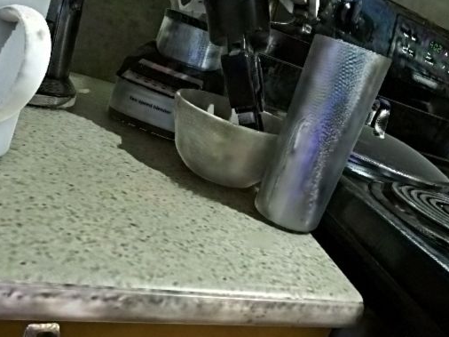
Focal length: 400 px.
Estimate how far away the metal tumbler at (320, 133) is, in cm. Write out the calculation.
True size ≈ 18.7 cm
Endpoints: (286, 227), (354, 45)
Size in the image = √((354 - 286)² + (227 - 45)²) = 194 px
Depth = focal length · true size / size in the image = 400 · 18.7 / 194 = 38.6 cm
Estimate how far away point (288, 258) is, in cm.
35.5
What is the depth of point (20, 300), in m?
0.225
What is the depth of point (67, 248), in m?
0.264
